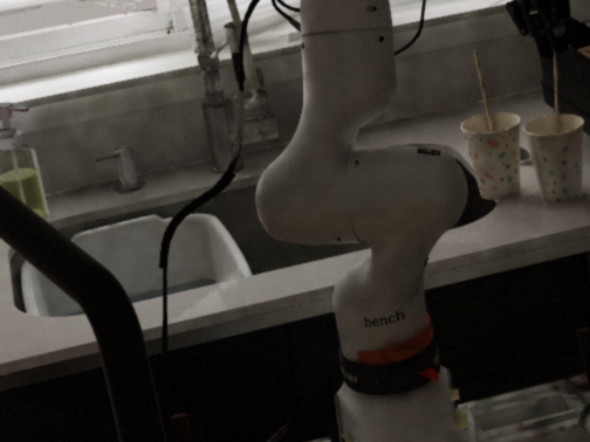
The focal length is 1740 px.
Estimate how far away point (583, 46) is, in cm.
266.3
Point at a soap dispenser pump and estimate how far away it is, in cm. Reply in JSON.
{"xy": [6, 136], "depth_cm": 267.2}
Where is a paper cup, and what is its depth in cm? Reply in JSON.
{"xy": [553, 149], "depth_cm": 246.7}
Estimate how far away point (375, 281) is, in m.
2.042
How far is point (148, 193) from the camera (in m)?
2.787
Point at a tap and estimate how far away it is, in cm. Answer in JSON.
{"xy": [196, 8], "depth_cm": 273.3}
